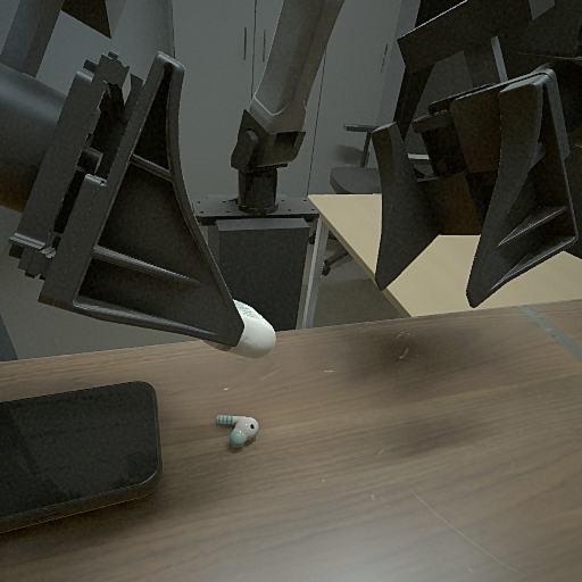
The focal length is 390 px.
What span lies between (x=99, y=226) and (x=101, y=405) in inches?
7.16

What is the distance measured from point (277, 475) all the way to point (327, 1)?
0.460 metres

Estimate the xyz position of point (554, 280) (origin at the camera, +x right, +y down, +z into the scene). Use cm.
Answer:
(72.2, -3.0, 107.3)

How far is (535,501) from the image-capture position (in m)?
0.268

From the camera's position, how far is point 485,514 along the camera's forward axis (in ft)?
0.844

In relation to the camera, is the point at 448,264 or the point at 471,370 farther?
the point at 448,264

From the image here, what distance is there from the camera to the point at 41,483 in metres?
0.227

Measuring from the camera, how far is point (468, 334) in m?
0.416

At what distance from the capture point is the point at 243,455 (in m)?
0.275

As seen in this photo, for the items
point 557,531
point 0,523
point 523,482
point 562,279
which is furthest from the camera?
point 562,279

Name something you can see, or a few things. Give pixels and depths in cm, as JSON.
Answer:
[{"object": "earbud", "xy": [238, 434], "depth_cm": 27.4}, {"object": "black phone", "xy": [86, 456], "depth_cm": 24.4}]

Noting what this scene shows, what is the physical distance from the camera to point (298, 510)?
0.810 ft

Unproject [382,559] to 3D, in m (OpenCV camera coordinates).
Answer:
(0.054, 0.157, 0.229)

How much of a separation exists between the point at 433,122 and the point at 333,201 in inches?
44.78

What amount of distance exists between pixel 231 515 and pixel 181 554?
0.034m

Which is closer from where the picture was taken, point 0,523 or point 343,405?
point 0,523

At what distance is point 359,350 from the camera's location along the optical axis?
0.378 metres

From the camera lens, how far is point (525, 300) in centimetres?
96.8
